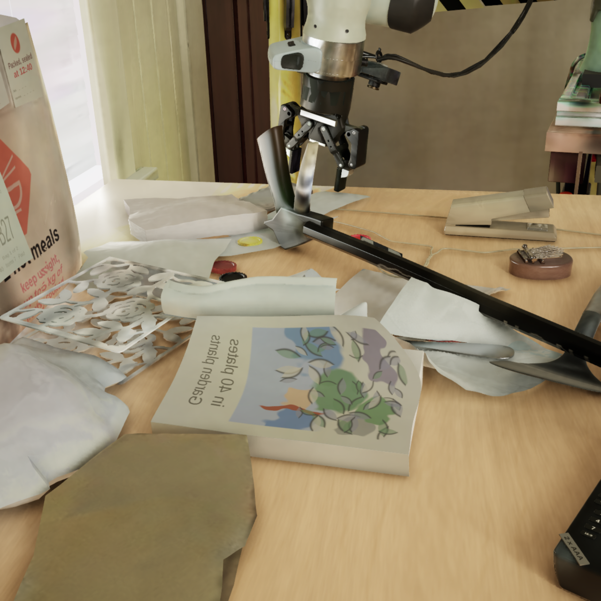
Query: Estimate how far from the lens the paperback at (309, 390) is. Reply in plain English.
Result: The paperback at (309, 390) is at a depth of 0.607 metres.
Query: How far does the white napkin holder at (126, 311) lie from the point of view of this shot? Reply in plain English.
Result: Measured from the camera, the white napkin holder at (126, 311) is 0.737 metres away.
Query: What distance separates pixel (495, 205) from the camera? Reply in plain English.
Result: Measured from the camera, pixel (495, 205) is 0.973 metres away.
